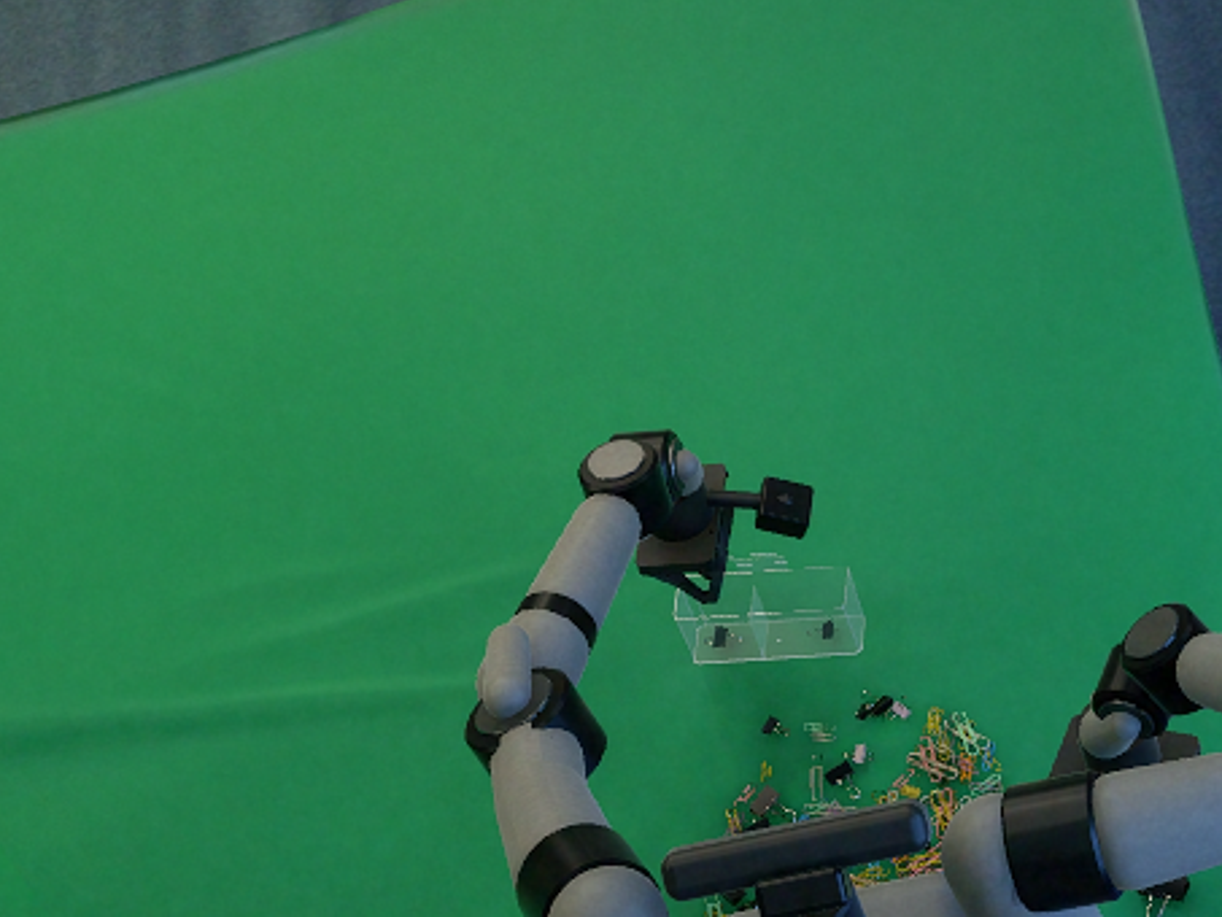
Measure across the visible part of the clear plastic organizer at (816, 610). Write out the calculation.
Physical size ≈ 15.5 cm
Opposite edges: (674, 612), (857, 600)
Apparent size = √((857 − 674)² + (612 − 600)²) = 183 px
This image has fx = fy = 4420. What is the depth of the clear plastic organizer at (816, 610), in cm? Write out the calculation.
Distance = focal length × physical size / apparent size = 4420 × 15.5 / 183 = 374.4 cm
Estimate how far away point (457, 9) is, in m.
4.303
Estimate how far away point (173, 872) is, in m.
3.700
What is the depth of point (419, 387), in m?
3.990
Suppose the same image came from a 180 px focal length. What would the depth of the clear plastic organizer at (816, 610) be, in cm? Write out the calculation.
Distance = focal length × physical size / apparent size = 180 × 15.5 / 183 = 15.2 cm
